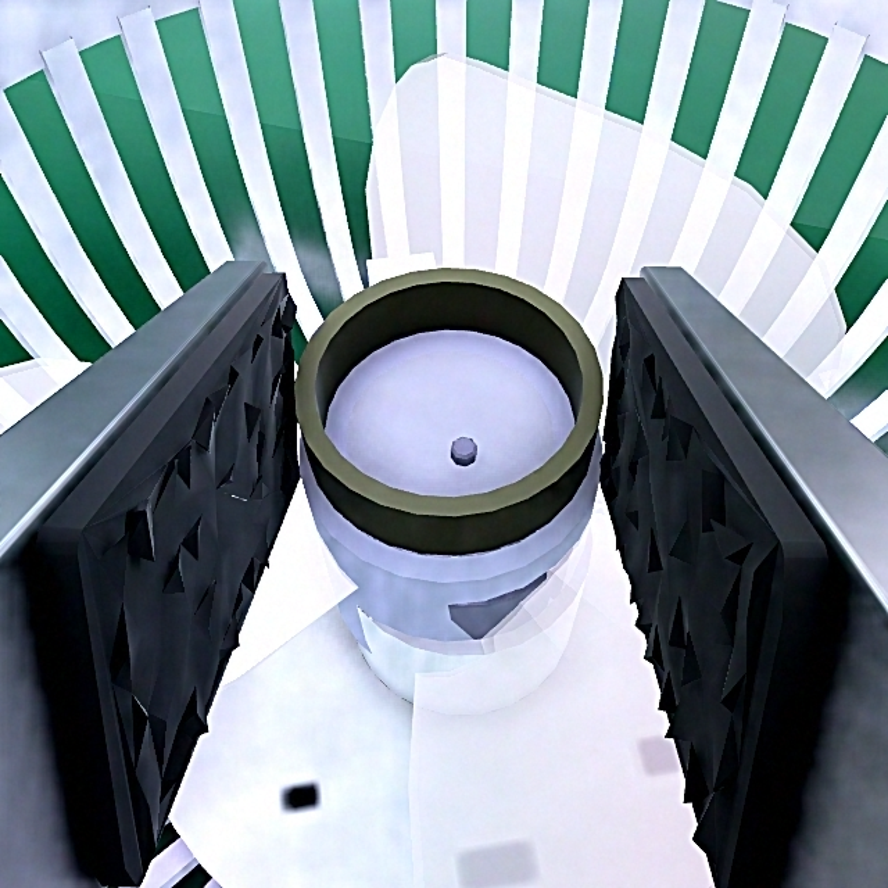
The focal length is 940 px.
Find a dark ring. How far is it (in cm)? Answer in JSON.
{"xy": [484, 292], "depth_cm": 9.4}
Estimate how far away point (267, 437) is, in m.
0.079
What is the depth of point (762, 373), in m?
0.061
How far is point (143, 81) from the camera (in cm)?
12.6
